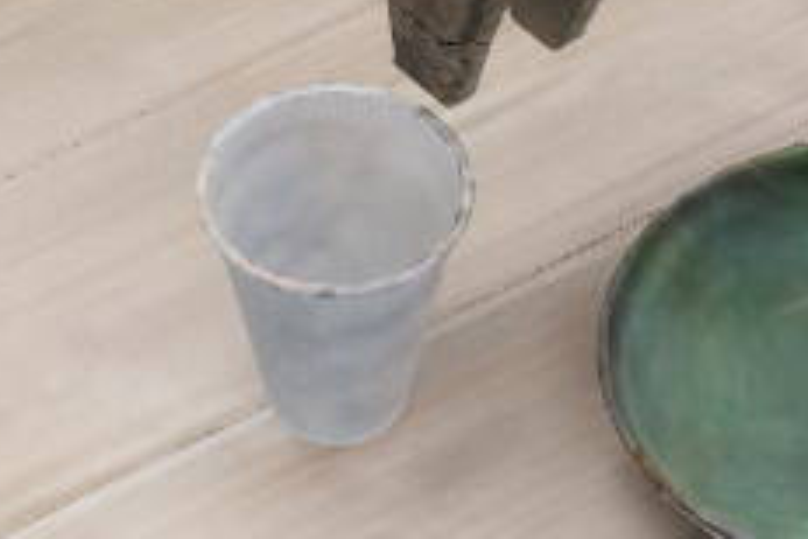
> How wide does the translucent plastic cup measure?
0.3ft
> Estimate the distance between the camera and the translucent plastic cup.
7.2ft
